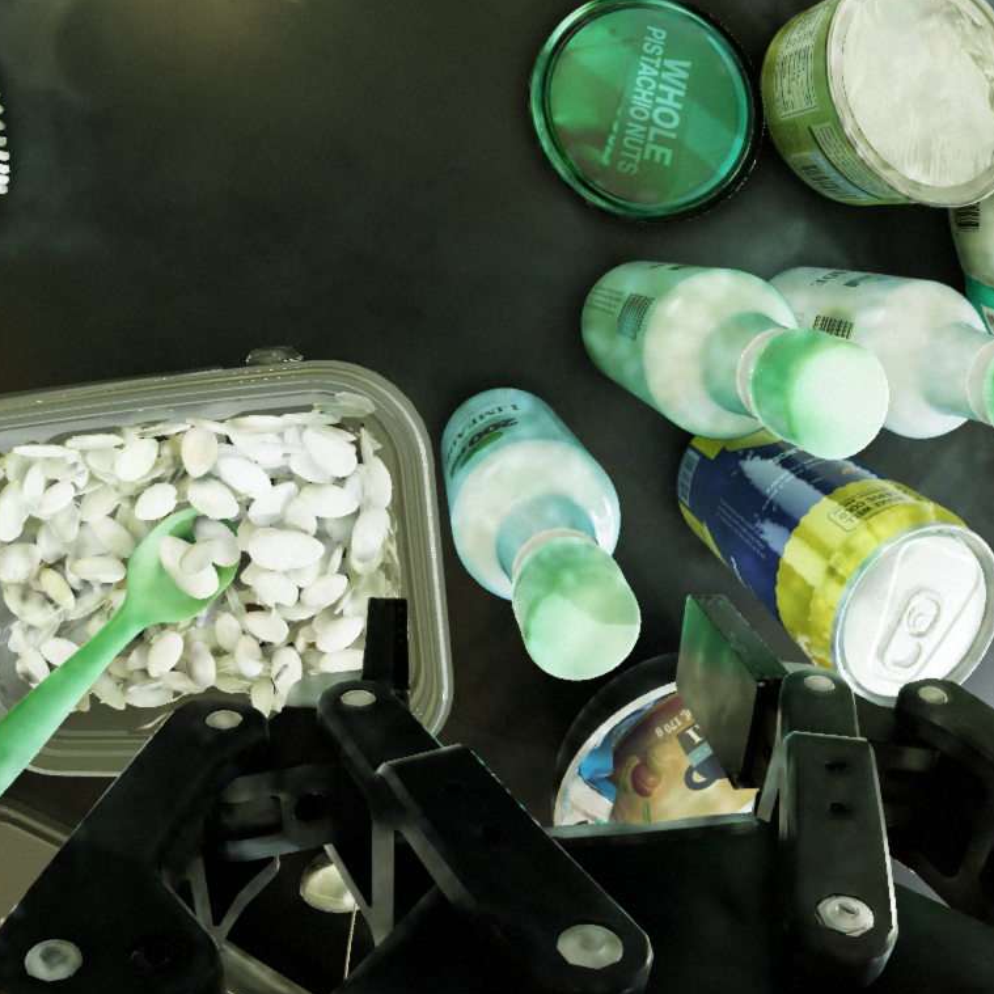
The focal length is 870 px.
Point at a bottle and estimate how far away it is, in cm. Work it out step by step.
Pixel: (506, 457)
Opposite edges: (449, 517), (590, 454)
Size in pixels = sqrt((590 - 449)**2 + (517 - 454)**2) = 154 px
True size ~ 4.2 cm
Depth = focal length * true size / size in pixels = 870 * 4.2 / 154 = 23.7 cm
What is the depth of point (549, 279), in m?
0.312
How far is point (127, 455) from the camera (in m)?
0.289
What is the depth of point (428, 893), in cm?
9.2
